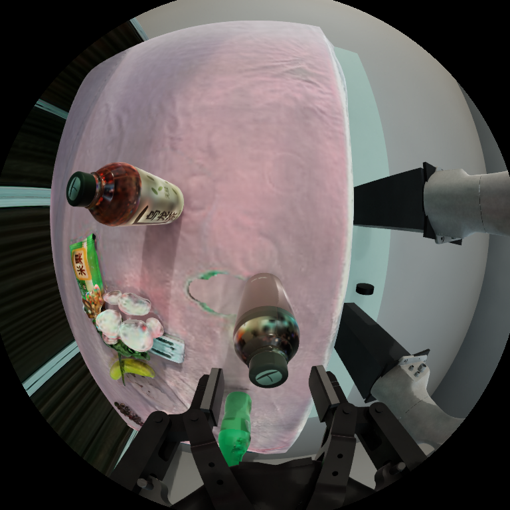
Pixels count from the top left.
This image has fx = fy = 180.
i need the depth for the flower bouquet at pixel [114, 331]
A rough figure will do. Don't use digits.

Nine inches.

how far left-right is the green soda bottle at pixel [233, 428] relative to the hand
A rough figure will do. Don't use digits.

Two inches left.

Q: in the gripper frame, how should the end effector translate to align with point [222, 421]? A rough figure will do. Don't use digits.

Three inches left, eleven inches down.

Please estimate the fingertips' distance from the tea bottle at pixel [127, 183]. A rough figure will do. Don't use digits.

Eight inches.

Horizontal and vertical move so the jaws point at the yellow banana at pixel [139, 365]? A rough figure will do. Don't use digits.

Eleven inches left, eight inches down.

